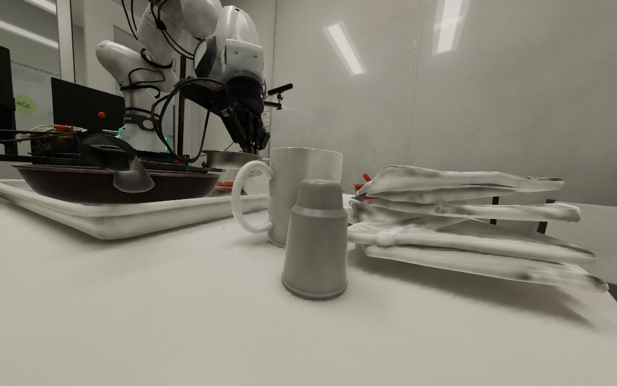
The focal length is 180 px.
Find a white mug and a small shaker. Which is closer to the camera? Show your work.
White mug: at (319, 161), depth: about 17.2 cm
Small shaker: at (321, 263), depth: about 10.7 cm
Comparison: 10.7 < 17.2
Answer: small shaker
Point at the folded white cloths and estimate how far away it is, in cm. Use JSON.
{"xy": [446, 257], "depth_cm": 12.3}
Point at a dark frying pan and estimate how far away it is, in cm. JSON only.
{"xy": [122, 186], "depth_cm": 25.0}
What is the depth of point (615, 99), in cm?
77.7
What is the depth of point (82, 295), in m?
0.100
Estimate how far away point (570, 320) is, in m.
0.105
